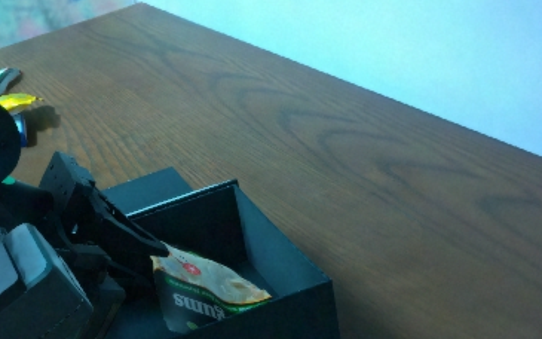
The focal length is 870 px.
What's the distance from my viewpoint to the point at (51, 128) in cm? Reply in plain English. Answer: Along the camera's viewing axis, the point at (51, 128) is 115.9 centimetres out.
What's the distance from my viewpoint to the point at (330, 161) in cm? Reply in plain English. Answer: Along the camera's viewing axis, the point at (330, 161) is 92.8 centimetres out.
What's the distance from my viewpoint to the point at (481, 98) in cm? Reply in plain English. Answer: Along the camera's viewing axis, the point at (481, 98) is 101.5 centimetres out.
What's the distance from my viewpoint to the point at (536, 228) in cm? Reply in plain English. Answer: Along the camera's viewing axis, the point at (536, 228) is 75.0 centimetres out.
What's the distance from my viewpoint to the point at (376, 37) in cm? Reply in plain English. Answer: Along the camera's viewing axis, the point at (376, 37) is 115.7 centimetres out.
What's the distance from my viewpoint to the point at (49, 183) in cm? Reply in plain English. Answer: Along the camera's viewing axis, the point at (49, 183) is 59.0 centimetres out.
